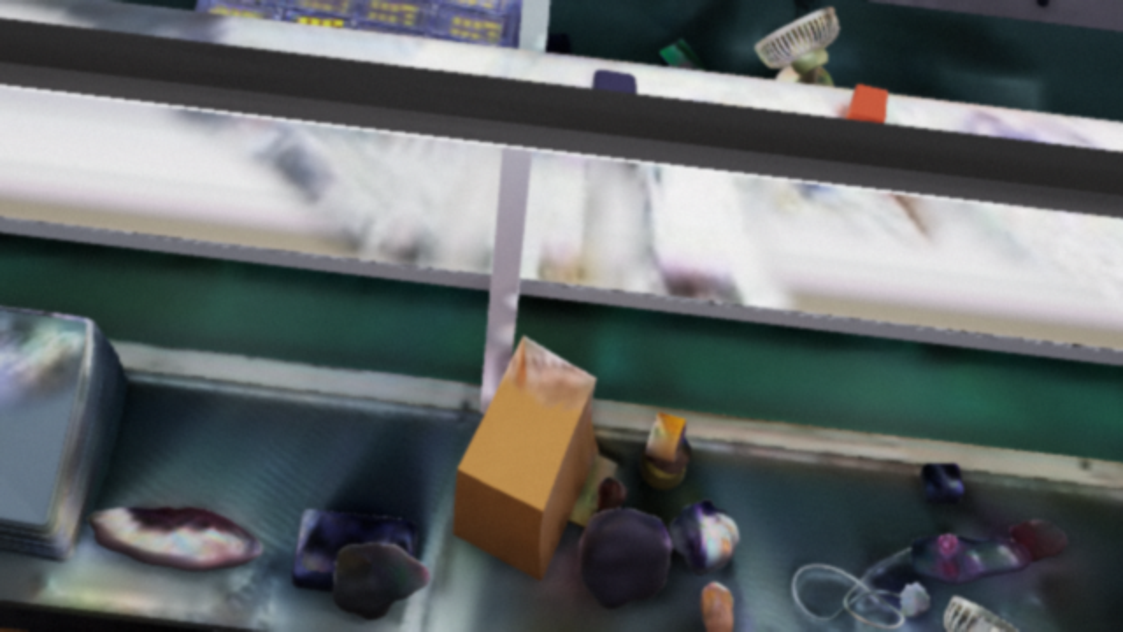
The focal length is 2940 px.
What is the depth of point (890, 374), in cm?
479.8
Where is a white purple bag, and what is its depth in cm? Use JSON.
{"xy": [697, 541], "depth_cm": 457.2}
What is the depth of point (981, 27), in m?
5.125
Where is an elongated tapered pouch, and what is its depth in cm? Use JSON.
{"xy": [213, 532], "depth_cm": 456.2}
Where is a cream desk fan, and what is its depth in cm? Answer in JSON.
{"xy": [799, 71], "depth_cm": 487.5}
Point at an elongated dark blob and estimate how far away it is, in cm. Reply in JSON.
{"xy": [987, 560], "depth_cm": 462.7}
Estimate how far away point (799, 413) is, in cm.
475.6
